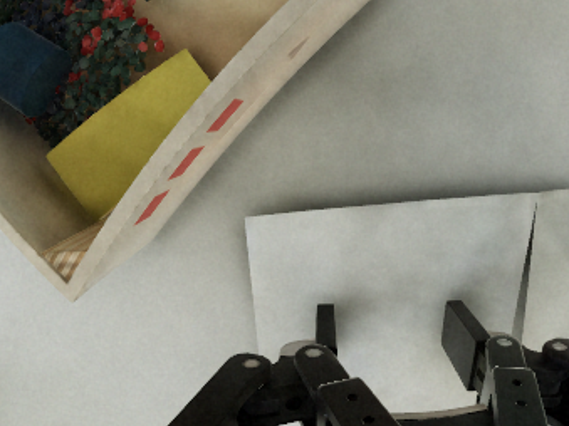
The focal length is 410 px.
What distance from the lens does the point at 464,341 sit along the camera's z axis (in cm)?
13.1

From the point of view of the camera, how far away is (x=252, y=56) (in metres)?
0.084

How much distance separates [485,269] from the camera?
15.0 cm

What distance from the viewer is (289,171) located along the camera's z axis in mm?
151

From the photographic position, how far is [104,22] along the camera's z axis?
0.132 m

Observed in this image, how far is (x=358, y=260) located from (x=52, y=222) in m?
0.110

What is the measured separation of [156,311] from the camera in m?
0.169

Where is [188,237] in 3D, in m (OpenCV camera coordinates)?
(-0.039, 0.009, 0.160)

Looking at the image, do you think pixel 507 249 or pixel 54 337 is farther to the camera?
pixel 54 337

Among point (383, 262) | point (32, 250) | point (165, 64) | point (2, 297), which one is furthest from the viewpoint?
point (2, 297)

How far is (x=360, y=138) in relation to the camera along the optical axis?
14.6 cm

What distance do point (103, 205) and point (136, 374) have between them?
0.314 feet

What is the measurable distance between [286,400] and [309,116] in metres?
0.098

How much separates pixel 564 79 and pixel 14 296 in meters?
0.275

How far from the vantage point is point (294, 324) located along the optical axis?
0.533 ft

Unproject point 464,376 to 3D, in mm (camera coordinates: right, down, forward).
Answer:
(64, 59, 128)

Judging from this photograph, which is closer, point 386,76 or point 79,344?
point 386,76
